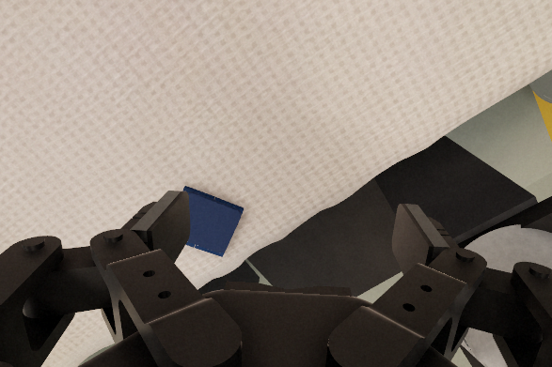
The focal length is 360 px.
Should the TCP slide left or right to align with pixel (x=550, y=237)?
right
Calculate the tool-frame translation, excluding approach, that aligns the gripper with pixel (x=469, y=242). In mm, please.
right by 193, then down by 136
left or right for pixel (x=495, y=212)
right
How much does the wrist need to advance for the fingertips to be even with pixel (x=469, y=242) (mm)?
217
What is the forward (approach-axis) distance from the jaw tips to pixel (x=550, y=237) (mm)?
194
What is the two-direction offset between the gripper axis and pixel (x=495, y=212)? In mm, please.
right by 222, then down by 105
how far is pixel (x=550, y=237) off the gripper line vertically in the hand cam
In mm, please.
down by 116
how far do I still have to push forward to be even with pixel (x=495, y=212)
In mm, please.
230
